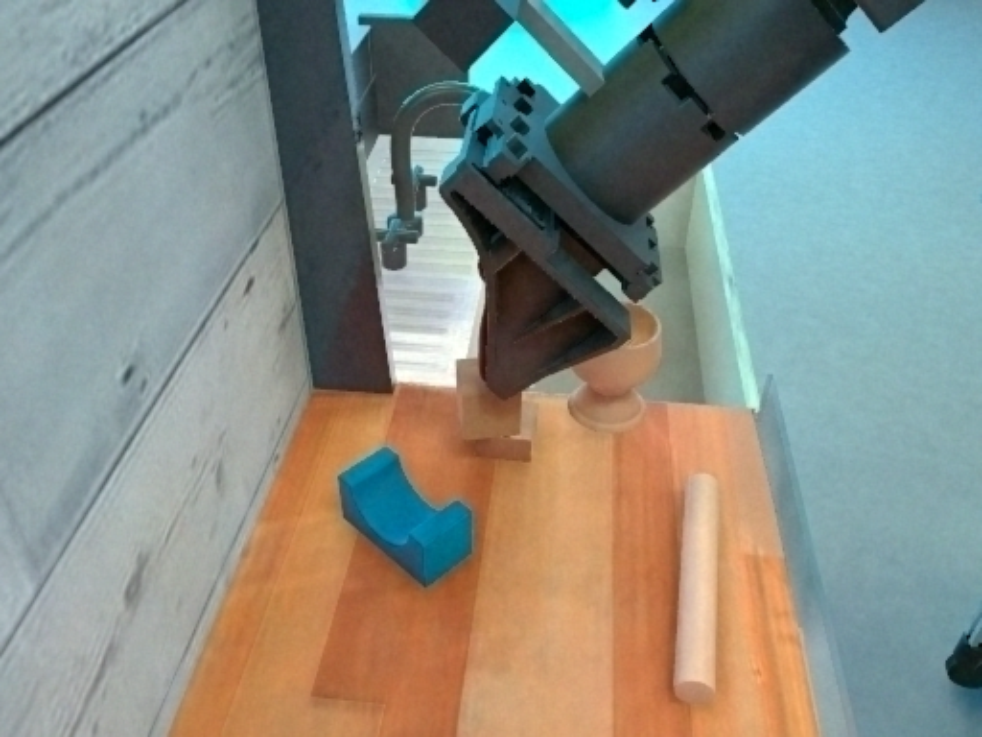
The light wooden rod sits 13.6 inches from the camera.
To fit around the light wooden rod, the fingers should spread 0.6 inches.
The estimated depth of the blue arch from the camera is 16.2 inches.
The distance of the wooden block @ (509, 446) from the light wooden rod @ (701, 680) is about 6.1 inches.
